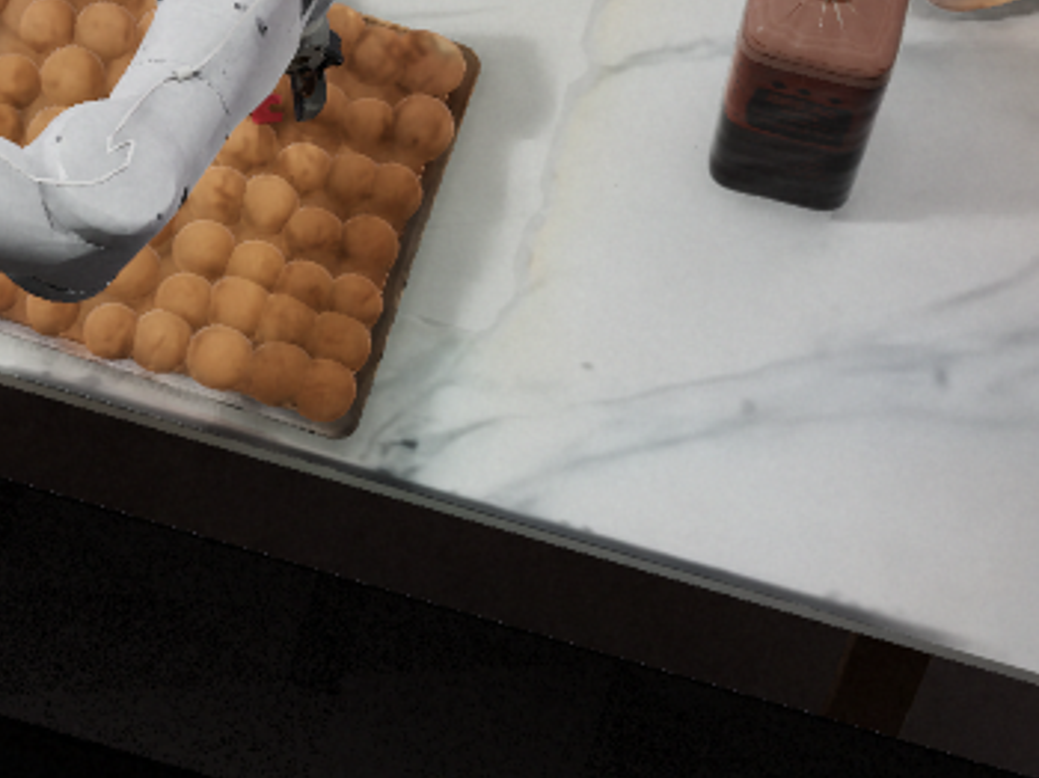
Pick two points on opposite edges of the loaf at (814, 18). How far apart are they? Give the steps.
Real size ≈ 11.4 cm
Opposite edges: (745, 1), (902, 40)
Apparent size = √((902 - 745)² + (40 - 1)²) = 162 px
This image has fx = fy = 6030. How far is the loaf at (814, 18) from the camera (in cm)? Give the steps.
Depth = focal length · real size / apparent size = 6030 · 11.4 / 162 = 424.3 cm
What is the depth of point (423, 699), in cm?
255.1
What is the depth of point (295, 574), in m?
2.46
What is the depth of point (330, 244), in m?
4.40
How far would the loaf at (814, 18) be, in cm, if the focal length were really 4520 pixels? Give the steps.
Depth = focal length · real size / apparent size = 4520 · 11.4 / 162 = 318.1 cm
